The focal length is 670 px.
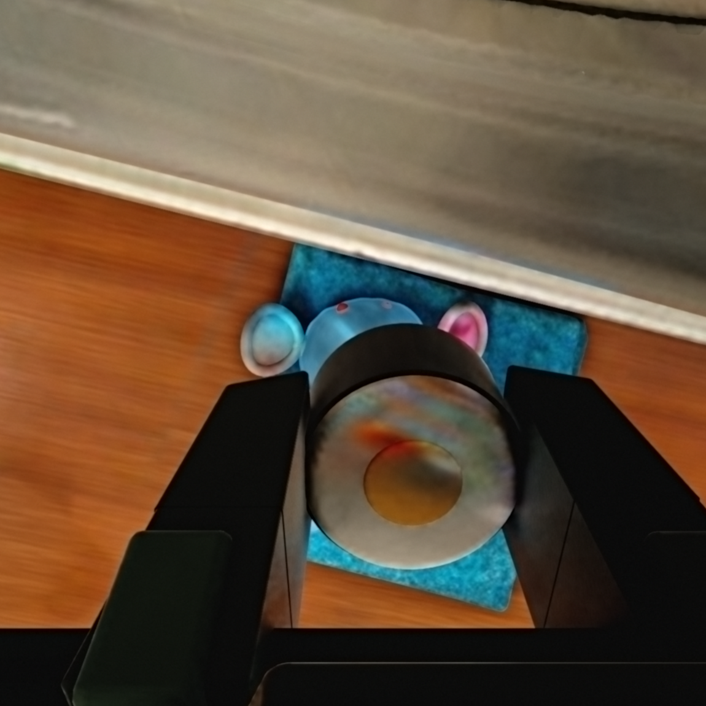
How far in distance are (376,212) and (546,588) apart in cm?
7.8

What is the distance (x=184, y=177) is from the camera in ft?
0.450

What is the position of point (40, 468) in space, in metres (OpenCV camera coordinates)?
(-0.105, 0.039, 0.226)

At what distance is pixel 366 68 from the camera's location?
12.3 cm

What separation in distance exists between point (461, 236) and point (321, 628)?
83mm

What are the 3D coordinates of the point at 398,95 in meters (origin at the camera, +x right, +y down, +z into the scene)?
(0.008, -0.048, 0.125)

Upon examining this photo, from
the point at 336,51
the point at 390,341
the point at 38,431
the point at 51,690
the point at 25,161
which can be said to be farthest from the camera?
the point at 38,431

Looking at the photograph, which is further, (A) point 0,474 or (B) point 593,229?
(A) point 0,474

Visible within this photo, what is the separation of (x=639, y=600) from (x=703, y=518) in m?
0.015

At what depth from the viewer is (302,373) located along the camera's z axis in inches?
3.73

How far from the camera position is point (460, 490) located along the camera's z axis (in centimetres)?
9.3

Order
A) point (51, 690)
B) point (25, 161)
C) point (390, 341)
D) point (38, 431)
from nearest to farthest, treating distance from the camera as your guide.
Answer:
point (51, 690)
point (390, 341)
point (25, 161)
point (38, 431)

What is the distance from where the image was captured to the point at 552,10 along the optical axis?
10.3 cm

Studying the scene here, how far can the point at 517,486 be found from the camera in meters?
0.093

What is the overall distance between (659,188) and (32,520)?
0.711 ft

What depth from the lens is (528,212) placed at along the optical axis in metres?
0.121

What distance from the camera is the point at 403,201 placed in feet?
0.422

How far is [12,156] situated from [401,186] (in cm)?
10.3

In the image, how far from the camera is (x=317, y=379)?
0.350 feet

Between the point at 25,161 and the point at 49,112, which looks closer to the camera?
the point at 49,112

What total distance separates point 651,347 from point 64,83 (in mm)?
189

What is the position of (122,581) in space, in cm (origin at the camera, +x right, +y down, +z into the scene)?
(-2.2, 2.1, 6.2)
